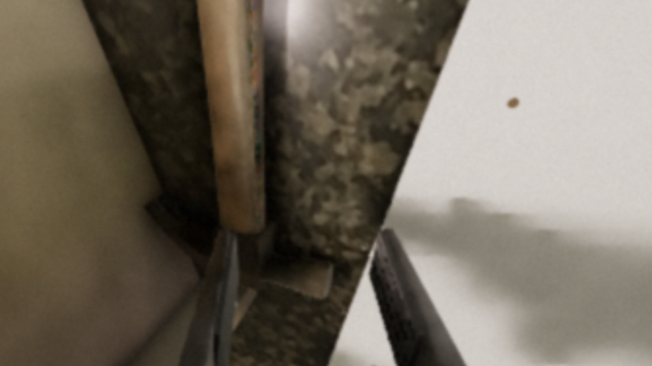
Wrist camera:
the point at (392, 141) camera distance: 7.7 in
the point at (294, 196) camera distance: 8.9 in
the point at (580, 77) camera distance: 6.1 in
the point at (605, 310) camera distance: 7.5 in
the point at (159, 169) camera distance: 9.7 in
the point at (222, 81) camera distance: 7.0 in
